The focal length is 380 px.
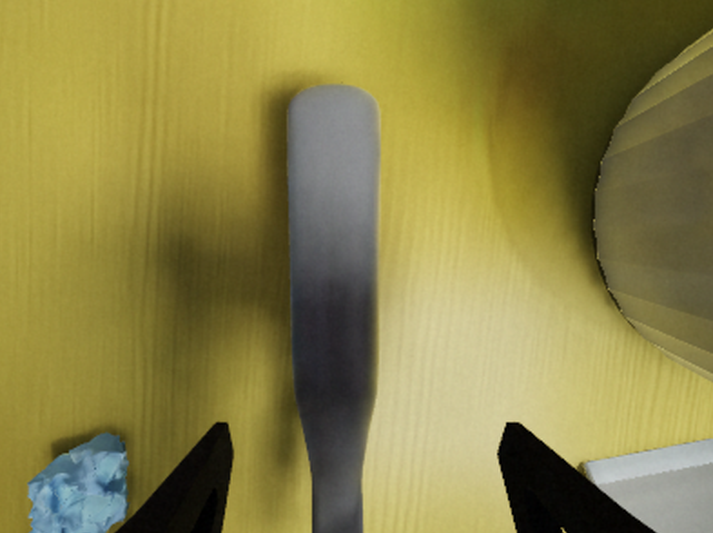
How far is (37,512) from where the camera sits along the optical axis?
0.172 metres

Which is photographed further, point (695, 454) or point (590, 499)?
point (695, 454)

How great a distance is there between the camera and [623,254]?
182mm

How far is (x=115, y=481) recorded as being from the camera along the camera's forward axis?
0.629 ft

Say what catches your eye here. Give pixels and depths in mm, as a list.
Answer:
- crumpled light blue paper [84, 490]: 176 mm
- small grey brush [336, 377]: 146 mm

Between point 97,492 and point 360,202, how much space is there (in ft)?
0.606

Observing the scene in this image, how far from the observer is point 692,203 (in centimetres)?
14.1

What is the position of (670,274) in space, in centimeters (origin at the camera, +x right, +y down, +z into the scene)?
(12.0, 0.3, 15.6)

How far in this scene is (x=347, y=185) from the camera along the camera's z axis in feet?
0.462

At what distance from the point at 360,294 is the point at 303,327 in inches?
0.98

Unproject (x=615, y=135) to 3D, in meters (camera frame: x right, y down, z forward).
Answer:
(0.125, -0.065, 0.196)

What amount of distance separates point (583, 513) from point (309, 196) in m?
0.115

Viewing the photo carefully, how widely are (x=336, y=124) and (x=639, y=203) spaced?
130 millimetres

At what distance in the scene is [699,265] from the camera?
0.463 ft

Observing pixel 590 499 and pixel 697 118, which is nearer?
pixel 590 499

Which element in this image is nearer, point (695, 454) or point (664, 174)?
point (664, 174)

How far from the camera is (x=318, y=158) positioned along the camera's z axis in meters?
0.139

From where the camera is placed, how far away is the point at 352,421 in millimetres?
146
